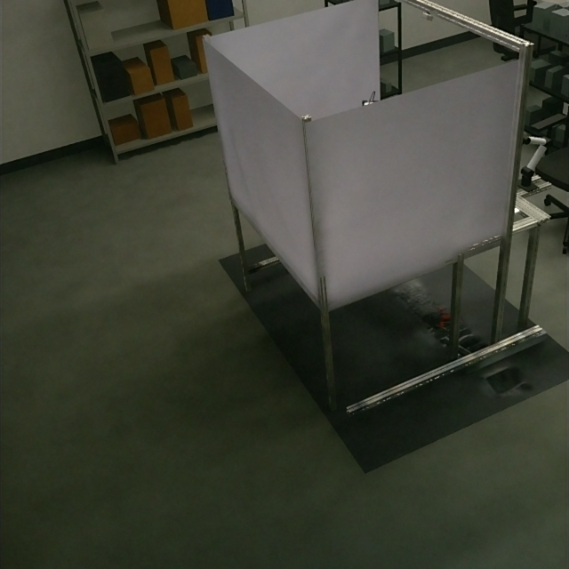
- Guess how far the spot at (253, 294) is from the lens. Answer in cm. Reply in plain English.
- The camera sees the spot at (253, 294) at a depth of 474 centimetres.
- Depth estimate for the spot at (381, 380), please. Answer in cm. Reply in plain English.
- The z-distance from the camera to the spot at (381, 380) is 402 centimetres.
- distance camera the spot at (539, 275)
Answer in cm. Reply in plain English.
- From the lens, the spot at (539, 275) is about 459 centimetres away.
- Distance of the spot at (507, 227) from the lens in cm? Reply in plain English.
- The spot at (507, 227) has a depth from the camera of 361 centimetres.
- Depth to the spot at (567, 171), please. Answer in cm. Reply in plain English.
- The distance between the lens and the spot at (567, 171) is 463 centimetres.
